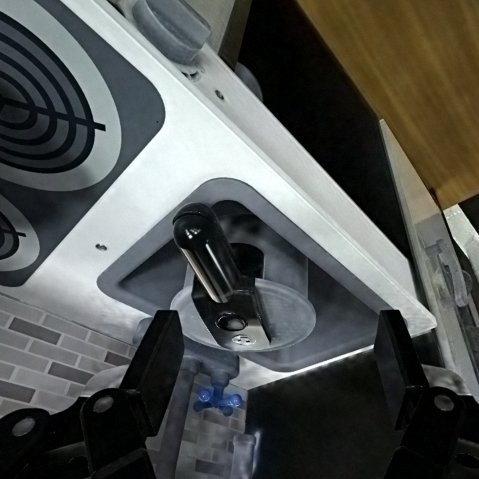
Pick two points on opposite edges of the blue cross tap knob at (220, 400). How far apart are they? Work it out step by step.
True span: about 4.4 cm
Edge pixels: (199, 397), (240, 403)
Span in pixels = sqrt((240 - 199)^2 + (403 - 397)^2) = 41 px
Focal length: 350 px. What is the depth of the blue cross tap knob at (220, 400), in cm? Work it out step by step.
Distance from the camera = focal length * true span / span in pixels = 350 * 4.4 / 41 = 37.6 cm
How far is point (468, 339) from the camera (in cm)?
44.2
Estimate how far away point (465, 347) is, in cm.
42.7
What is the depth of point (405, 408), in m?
0.106
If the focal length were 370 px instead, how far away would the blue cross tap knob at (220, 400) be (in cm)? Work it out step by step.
Distance from the camera = focal length * true span / span in pixels = 370 * 4.4 / 41 = 39.7 cm
